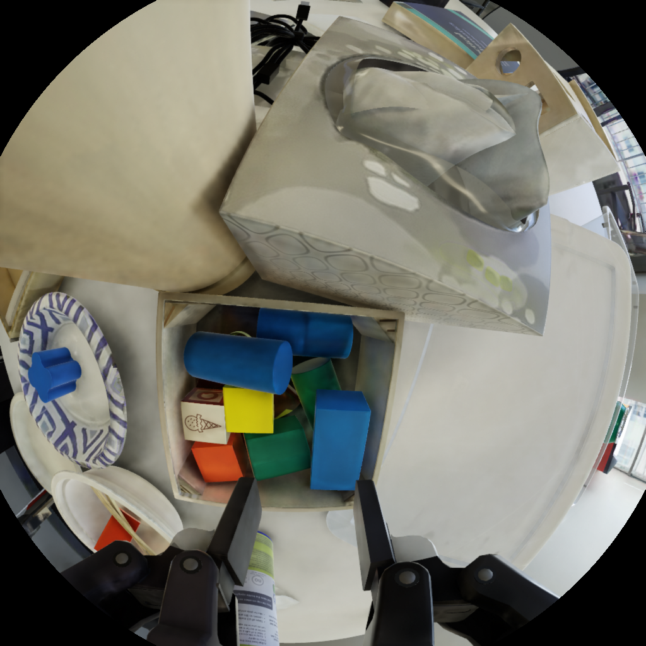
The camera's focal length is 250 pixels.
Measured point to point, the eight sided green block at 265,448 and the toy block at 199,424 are 4.3 cm apart.
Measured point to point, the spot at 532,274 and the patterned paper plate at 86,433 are 32.6 cm apart.
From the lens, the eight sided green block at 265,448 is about 13.7 cm away.
